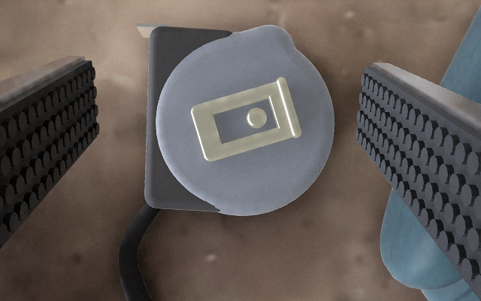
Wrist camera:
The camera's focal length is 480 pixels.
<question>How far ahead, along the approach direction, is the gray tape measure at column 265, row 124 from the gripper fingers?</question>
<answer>About 7 millimeters</answer>
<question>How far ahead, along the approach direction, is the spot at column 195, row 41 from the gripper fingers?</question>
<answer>About 17 millimeters</answer>
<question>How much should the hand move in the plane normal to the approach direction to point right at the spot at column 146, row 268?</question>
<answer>Left 29 millimeters and down 63 millimeters</answer>
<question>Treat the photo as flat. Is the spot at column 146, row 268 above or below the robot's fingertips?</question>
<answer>Below</answer>
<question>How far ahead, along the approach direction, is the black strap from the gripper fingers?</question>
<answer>About 9 millimeters</answer>
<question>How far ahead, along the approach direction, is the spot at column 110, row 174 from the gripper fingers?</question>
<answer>About 25 millimeters</answer>
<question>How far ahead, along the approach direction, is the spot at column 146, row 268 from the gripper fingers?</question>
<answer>About 14 millimeters</answer>
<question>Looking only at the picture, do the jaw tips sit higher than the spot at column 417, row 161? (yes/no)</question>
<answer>Yes</answer>
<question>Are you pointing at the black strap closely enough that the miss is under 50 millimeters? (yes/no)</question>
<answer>No</answer>
